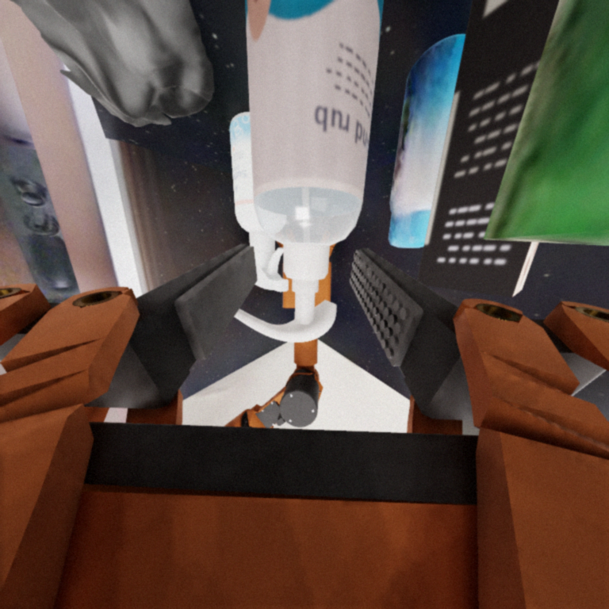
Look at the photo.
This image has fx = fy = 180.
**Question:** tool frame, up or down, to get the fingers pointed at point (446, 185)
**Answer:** Up

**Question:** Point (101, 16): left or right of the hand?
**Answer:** Left

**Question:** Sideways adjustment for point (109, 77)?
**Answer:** Left: 0.141 metres

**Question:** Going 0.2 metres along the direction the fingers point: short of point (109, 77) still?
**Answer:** No

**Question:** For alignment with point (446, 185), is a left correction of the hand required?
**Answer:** No

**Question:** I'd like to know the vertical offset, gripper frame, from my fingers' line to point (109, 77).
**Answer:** Up: 0.108 metres

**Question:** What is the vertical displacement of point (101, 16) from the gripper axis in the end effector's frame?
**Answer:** Up: 0.125 metres

